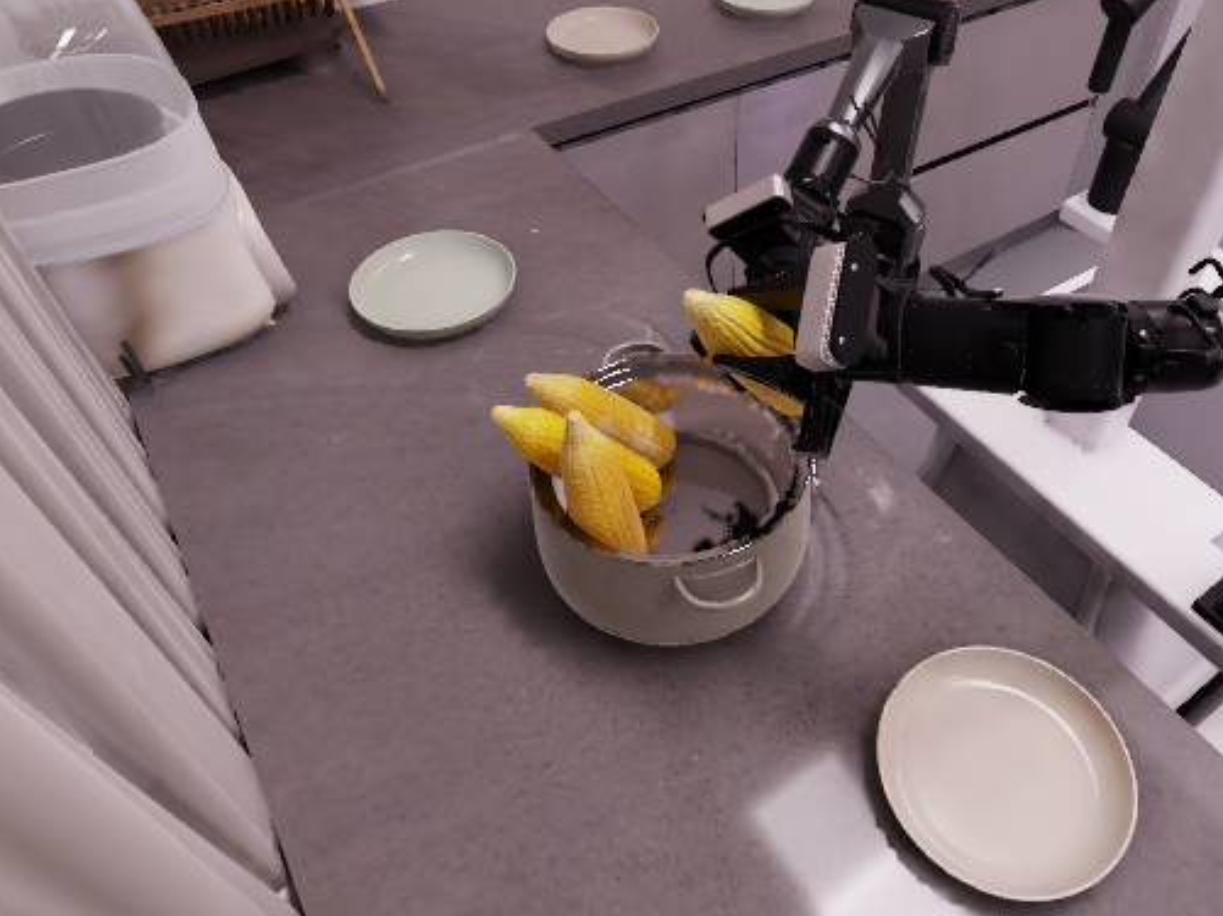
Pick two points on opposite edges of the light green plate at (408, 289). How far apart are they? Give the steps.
Actual size ≈ 19.3 cm
Opposite edges: (349, 285), (512, 285)
Apparent size = 512 - 349 = 163 px
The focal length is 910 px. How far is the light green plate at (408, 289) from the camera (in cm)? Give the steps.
Distance from the camera = focal length · actual size / apparent size = 910 · 19.3 / 163 = 107.7 cm
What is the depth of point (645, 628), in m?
0.752
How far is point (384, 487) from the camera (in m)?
0.918
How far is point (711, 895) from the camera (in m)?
0.659
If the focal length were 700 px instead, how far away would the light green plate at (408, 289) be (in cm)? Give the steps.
Distance from the camera = focal length · actual size / apparent size = 700 · 19.3 / 163 = 82.9 cm
